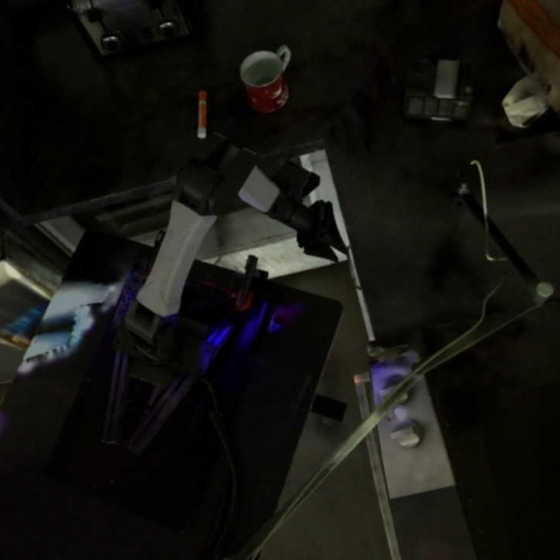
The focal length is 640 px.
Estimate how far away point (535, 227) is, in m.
1.207
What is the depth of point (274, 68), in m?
1.399
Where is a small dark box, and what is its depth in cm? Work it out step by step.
Pixel: (451, 93)
Edge pixels: (405, 87), (473, 92)
Span in pixels = √((473 − 405)² + (92 − 87)²) = 68 px
True span ≈ 13.0 cm
Depth = focal length × true span ÷ span in pixels = 640 × 13.0 ÷ 68 = 122.4 cm
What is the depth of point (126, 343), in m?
1.241
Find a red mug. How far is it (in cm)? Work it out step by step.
Pixel: (259, 82)
Edge pixels: (262, 50), (276, 109)
Span in pixels = √((276 − 262)² + (109 − 50)²) = 61 px
True span ≈ 12.7 cm
Depth = focal length × true span ÷ span in pixels = 640 × 12.7 ÷ 61 = 133.2 cm
